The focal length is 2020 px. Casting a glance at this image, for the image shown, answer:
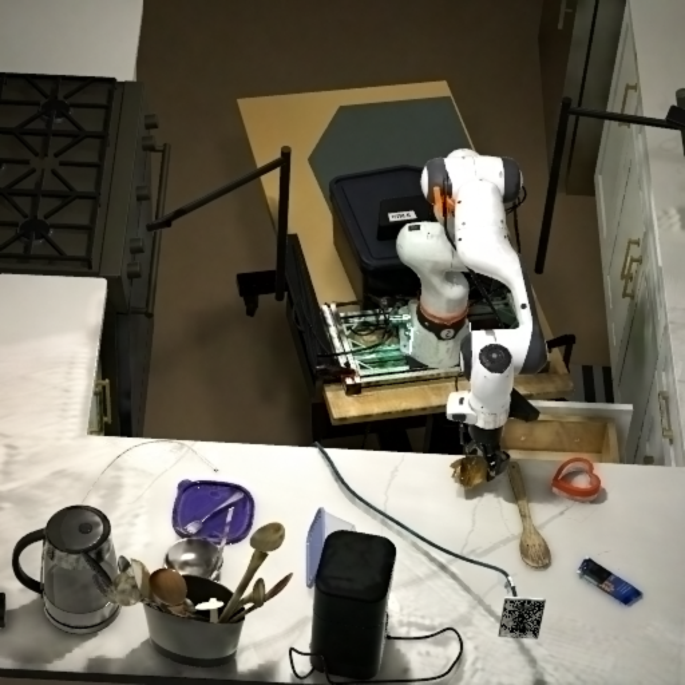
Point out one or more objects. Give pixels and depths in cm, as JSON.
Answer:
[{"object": "heart shaped container", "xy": [579, 493], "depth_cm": 437.1}, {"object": "black appliance", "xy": [340, 614], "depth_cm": 389.5}, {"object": "utensil holder", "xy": [189, 642], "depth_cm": 397.1}]

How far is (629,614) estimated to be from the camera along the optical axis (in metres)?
4.18

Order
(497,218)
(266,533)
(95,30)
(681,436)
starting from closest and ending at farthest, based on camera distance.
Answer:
(266,533) → (497,218) → (681,436) → (95,30)

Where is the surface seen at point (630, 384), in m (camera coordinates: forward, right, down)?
(5.467, 0.779, 0.114)

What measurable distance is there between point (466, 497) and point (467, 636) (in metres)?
0.38

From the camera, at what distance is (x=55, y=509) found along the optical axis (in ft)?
14.12

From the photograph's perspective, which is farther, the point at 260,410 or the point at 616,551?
the point at 260,410

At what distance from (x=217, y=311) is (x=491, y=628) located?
2.17 metres

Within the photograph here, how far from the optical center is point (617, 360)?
224.87 inches

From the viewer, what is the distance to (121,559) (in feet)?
12.94

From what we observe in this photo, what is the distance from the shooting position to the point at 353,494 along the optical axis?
434.1 cm

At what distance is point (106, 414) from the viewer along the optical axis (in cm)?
516.3

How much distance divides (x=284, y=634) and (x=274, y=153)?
69.39 inches

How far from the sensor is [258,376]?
232.05 inches

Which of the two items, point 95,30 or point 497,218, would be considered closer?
point 497,218

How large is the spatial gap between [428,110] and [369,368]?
3.491ft

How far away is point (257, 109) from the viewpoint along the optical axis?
220.46 inches

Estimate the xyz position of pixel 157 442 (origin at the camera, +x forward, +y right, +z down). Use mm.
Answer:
(4456, -408, 220)
